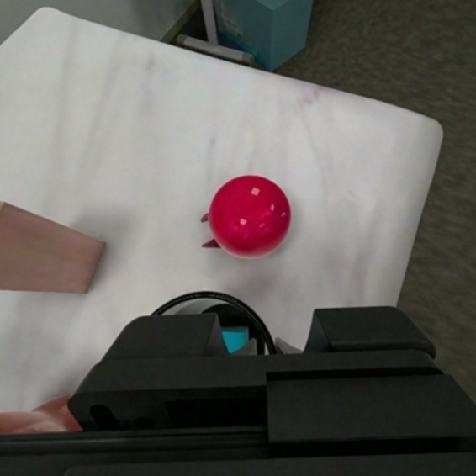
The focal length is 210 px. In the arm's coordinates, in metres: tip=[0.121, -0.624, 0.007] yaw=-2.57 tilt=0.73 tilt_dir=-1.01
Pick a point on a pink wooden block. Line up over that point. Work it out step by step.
Pink wooden block: at (35, 246)
Spot straight below the gripper: (264, 336)
Offset right in the image ≈ -0.182 m
Offset up in the image ≈ 0.076 m
Image right, in the arm's axes = (cos(yaw), sin(yaw)) = (cos(-2.57), sin(-2.57)) = (-0.841, -0.541)
Image up, in the arm's axes = (-sin(yaw), cos(yaw)) = (0.541, -0.841)
Move = offset right * image right + offset up * image up = -0.182 * (-0.841, -0.541) + 0.076 * (0.541, -0.841) = (0.194, 0.035) m
Goal = tip + move = (0.121, -0.624) + (0.194, 0.035) = (0.315, -0.589) m
Distance to move = sqrt(0.194^2 + 0.035^2) = 0.197 m
Lined up to begin with (within 0.02 m)? 0.197 >= 0.02, so no
